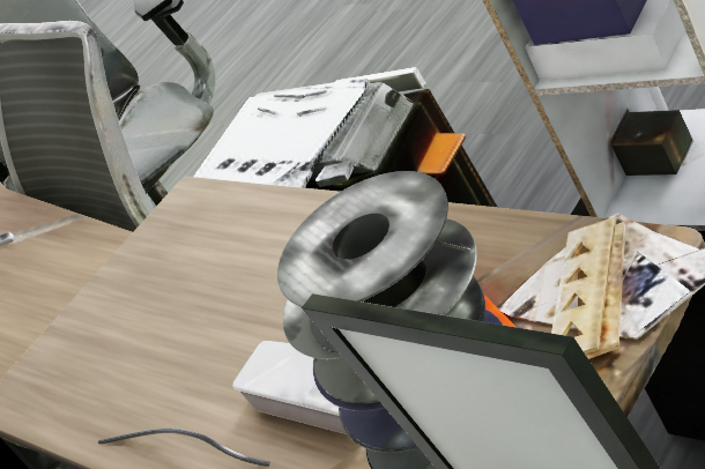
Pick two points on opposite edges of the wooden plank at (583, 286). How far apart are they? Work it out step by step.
Real size ≈ 8.3 cm
Endpoints: (559, 285), (621, 289)
Apparent size = √((621 - 559)² + (289 - 285)²) = 62 px
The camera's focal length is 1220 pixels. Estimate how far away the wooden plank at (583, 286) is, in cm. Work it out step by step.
Distance from the camera = focal length · real size / apparent size = 1220 · 8.3 / 62 = 163.3 cm
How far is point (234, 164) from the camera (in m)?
2.85
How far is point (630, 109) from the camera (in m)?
2.18
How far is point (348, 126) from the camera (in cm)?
276.8
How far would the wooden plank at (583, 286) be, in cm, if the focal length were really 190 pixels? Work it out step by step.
Distance from the camera = focal length · real size / apparent size = 190 · 8.3 / 62 = 25.4 cm
